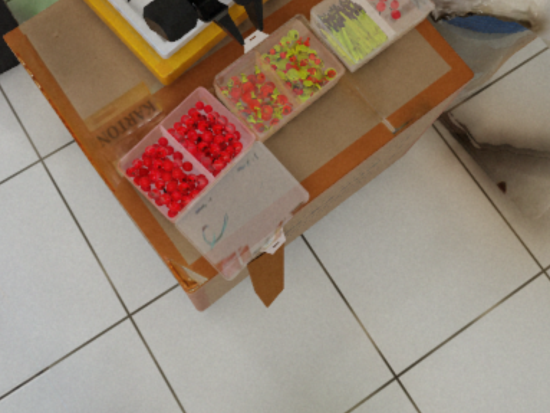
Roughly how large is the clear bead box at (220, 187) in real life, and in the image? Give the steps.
True span ≈ 19.5 cm
Edges: (158, 123), (278, 247)
Span in the image = sqrt((278 - 158)^2 + (247 - 123)^2) = 173 px
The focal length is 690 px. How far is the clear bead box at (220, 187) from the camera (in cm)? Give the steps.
Distance = focal length * true span / span in the image = 690 * 19.5 / 173 = 77.8 cm
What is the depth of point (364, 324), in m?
1.092
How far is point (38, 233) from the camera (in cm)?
112.7
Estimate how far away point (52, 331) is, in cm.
107.9
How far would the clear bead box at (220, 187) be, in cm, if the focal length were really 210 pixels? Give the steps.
Distance = focal length * true span / span in the image = 210 * 19.5 / 173 = 23.7 cm
